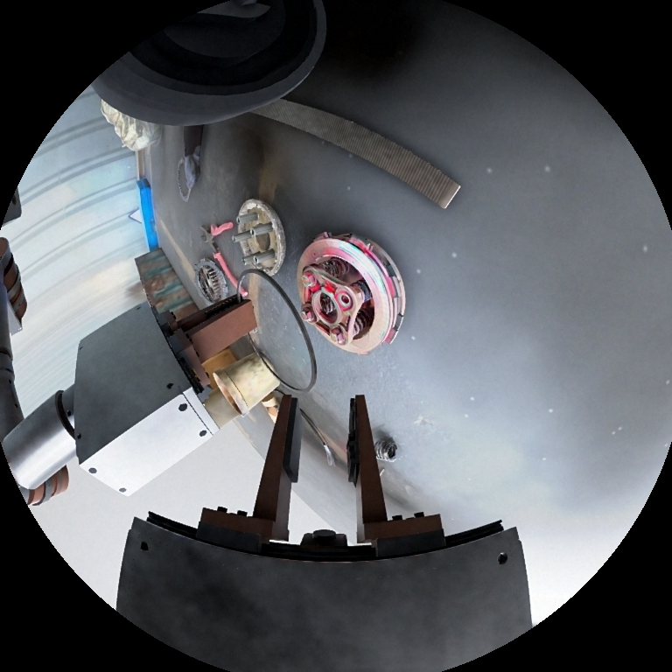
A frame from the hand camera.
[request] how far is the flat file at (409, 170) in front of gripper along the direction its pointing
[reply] 10.6 cm
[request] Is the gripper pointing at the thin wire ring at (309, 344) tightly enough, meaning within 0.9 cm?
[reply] No
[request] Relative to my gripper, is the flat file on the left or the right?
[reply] Right
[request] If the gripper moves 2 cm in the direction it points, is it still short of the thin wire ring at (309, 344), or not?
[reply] Yes
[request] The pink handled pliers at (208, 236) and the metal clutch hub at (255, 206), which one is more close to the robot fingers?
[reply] The metal clutch hub
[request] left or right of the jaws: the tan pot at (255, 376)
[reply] Left
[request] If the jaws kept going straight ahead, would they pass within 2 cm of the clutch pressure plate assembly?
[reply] No
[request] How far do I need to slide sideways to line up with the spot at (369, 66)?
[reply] Right: 3.2 cm
